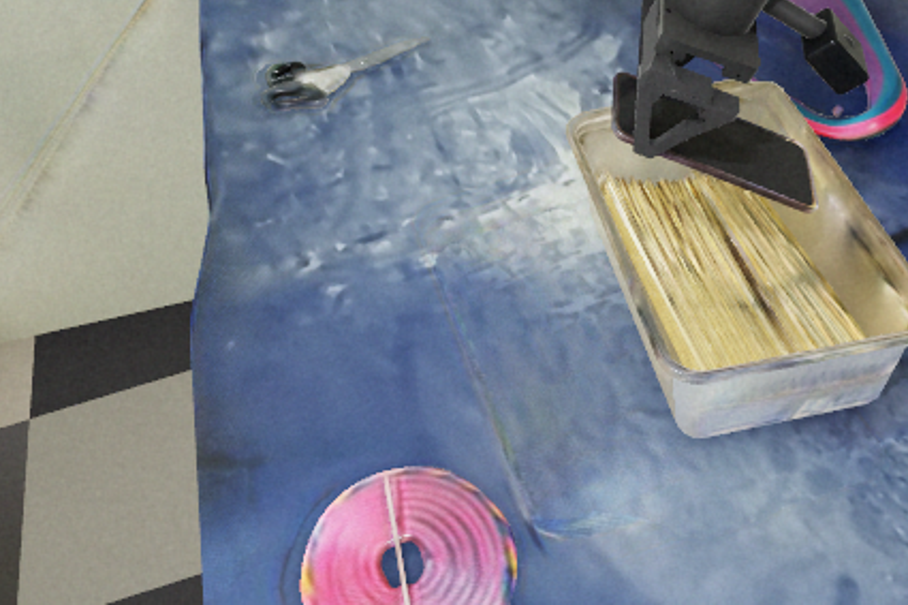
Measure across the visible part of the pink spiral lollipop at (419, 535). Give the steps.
Physical size ≈ 14.5 cm
Opposite edges: (312, 535), (514, 535)
Size in pixels = 514 − 312 = 202 px
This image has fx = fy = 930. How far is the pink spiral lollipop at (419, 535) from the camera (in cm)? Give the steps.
Depth = focal length × physical size ÷ size in pixels = 930 × 14.5 ÷ 202 = 66.8 cm
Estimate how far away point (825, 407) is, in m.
0.67
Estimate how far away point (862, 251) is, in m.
0.68
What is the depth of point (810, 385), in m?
0.64
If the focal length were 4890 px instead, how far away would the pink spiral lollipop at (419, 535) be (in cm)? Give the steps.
Depth = focal length × physical size ÷ size in pixels = 4890 × 14.5 ÷ 202 = 351.0 cm
